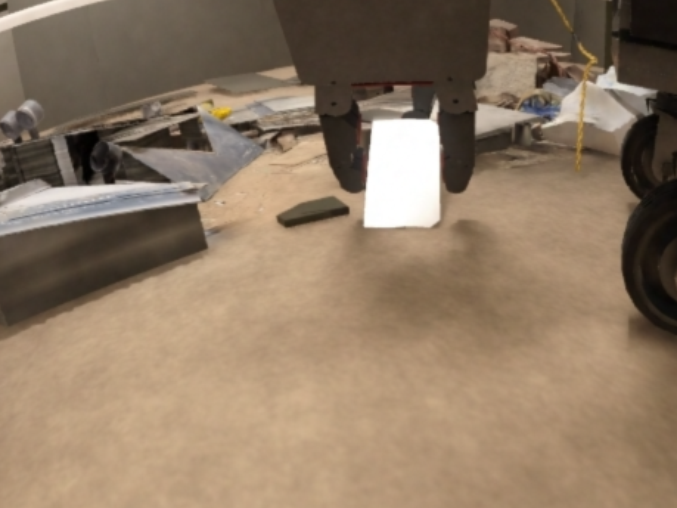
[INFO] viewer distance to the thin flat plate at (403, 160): 0.657 m
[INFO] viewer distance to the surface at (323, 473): 0.283 m
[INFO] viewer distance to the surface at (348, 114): 0.497 m
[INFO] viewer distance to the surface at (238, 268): 0.549 m
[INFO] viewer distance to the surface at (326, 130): 0.504 m
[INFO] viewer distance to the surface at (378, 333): 0.412 m
